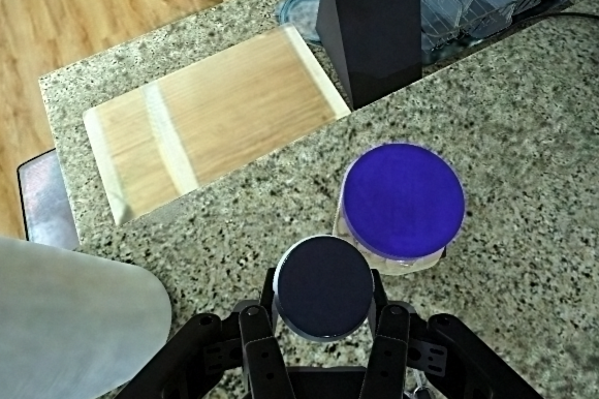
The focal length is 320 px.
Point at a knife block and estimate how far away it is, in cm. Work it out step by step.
Location: (389, 48)
Endpoints: (317, 17), (420, 1)
Apparent span = √((420 - 317)² + (17 - 1)²) = 104 px
True span ≈ 19.8 cm
Depth = focal length · true span / apparent span = 320 · 19.8 / 104 = 60.9 cm
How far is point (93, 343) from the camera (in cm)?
26.9
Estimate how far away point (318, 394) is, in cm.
10.3
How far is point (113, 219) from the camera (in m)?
0.594
